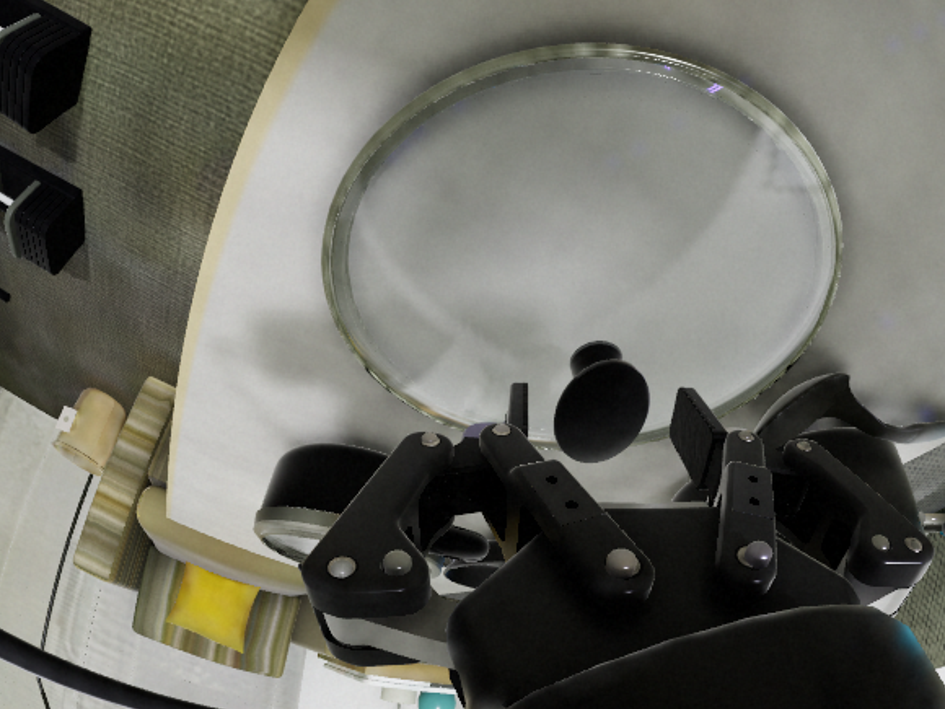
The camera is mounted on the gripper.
how much left or right till im lined up with the black serving spoon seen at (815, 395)
Answer in centimeters. Tell me briefly.
15.1 cm right, more or less.

how much left or right till im lined up with pixel (284, 450)
Answer in centimeters. Tell me briefly.
22.3 cm left, more or less.

how much left or right till im lined up with pixel (843, 382)
Answer in centimeters. Tell me briefly.
16.5 cm right, more or less.

